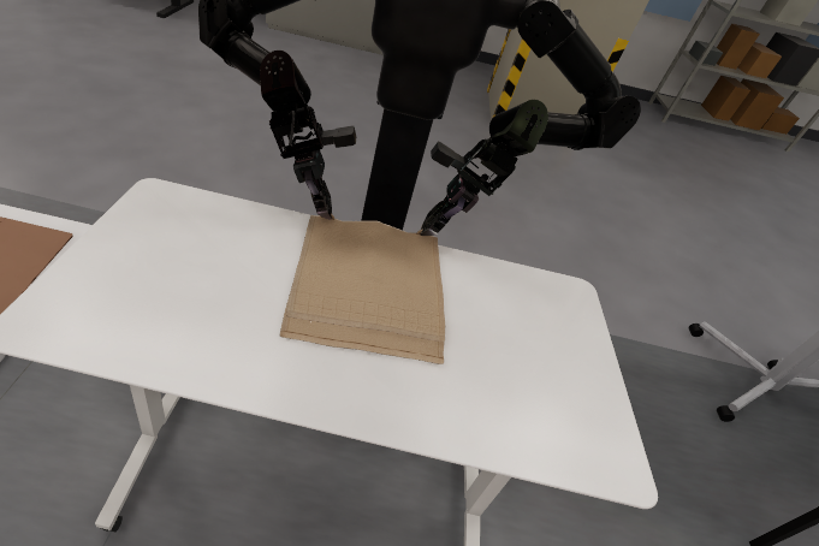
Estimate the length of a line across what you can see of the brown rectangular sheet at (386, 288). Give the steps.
Real size ≈ 33.7 cm
Edge pixels: (294, 274), (443, 298)
Size in pixels = √((443 - 294)² + (298 - 274)²) = 151 px
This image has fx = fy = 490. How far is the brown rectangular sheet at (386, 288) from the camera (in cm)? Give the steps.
Depth = focal length × real size / size in pixels = 490 × 33.7 / 151 = 109.4 cm
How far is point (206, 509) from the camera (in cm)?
144.4
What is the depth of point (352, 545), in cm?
144.0
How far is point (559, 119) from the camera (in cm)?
111.0
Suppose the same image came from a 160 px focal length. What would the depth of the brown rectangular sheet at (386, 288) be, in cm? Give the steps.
Depth = focal length × real size / size in pixels = 160 × 33.7 / 151 = 35.7 cm
